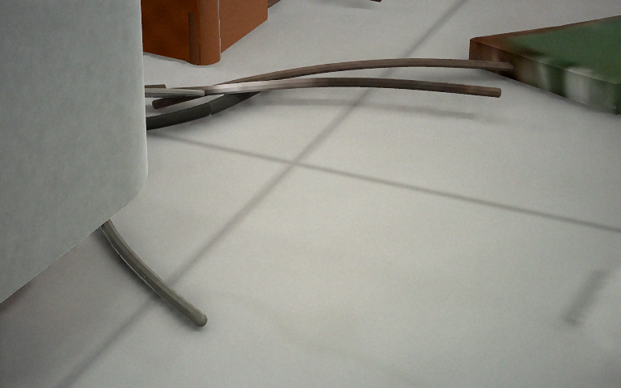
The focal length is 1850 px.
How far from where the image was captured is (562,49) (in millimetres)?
868

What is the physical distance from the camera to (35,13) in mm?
578

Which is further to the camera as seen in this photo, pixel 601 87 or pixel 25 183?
pixel 601 87

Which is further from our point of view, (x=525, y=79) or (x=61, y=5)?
(x=525, y=79)

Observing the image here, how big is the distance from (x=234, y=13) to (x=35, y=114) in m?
0.33

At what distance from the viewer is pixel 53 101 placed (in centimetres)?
59.9

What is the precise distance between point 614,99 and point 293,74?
0.483 feet

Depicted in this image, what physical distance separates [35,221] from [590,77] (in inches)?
13.02

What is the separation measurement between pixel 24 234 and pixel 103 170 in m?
0.05

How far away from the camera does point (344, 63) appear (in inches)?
33.89

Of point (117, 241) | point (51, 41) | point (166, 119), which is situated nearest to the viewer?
point (51, 41)

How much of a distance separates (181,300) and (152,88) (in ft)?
0.56

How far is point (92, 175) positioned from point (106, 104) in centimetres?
2.5

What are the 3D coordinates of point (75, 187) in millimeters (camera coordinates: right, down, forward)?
(-79, -2, 623)

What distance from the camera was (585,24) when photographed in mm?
889

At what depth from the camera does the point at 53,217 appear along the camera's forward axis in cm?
61.5

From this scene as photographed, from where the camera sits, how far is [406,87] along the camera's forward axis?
0.84 metres

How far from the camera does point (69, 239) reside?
0.63 m

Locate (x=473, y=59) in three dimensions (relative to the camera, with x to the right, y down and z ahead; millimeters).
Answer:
(78, -65, 889)

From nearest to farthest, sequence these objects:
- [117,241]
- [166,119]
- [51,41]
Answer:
[51,41]
[117,241]
[166,119]

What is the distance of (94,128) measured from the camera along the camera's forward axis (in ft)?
2.05

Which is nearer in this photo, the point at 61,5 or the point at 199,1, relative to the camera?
the point at 61,5

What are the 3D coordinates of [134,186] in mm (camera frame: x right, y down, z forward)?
(-63, -3, 659)
